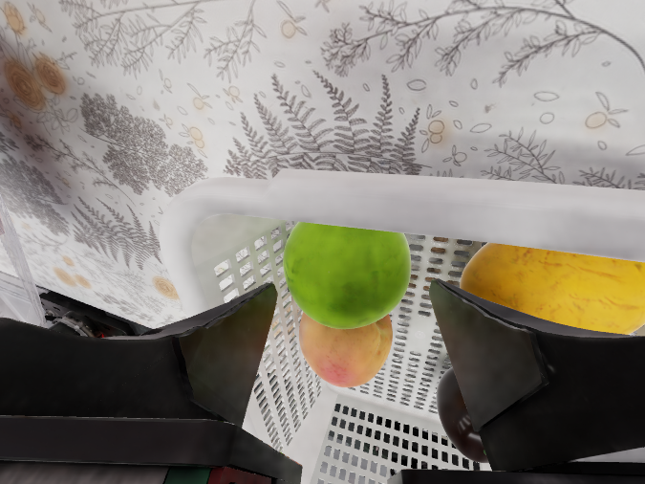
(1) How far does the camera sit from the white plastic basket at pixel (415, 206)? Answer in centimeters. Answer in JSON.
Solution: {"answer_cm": 6.7}
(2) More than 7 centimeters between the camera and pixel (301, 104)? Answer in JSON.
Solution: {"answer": true}
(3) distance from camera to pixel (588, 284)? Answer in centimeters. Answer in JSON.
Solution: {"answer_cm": 10.3}
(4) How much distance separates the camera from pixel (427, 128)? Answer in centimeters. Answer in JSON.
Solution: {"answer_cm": 14.7}
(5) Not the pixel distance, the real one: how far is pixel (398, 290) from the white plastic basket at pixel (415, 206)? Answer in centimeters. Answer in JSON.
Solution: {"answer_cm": 7.9}
